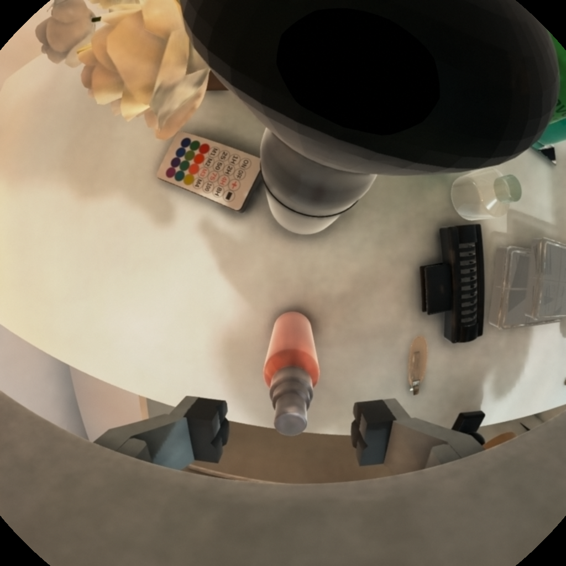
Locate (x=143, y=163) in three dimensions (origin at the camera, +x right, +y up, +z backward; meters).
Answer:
(-0.123, 0.106, -0.183)

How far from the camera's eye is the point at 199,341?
0.670 feet

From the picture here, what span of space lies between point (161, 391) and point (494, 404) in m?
0.380

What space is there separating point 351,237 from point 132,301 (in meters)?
0.198

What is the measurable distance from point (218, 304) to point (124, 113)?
0.502 ft

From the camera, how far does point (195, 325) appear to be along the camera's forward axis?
202mm

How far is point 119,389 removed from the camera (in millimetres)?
1234

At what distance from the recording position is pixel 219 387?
0.690 ft

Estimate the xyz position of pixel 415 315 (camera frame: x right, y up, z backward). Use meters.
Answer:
(0.112, -0.027, -0.193)

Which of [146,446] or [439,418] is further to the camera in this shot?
[439,418]

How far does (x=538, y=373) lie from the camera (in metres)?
0.197

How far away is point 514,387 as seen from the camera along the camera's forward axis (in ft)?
0.657

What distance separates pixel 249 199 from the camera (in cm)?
17.9

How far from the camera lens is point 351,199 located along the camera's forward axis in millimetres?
87

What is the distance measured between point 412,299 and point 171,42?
0.223 m

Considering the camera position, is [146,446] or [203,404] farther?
[203,404]
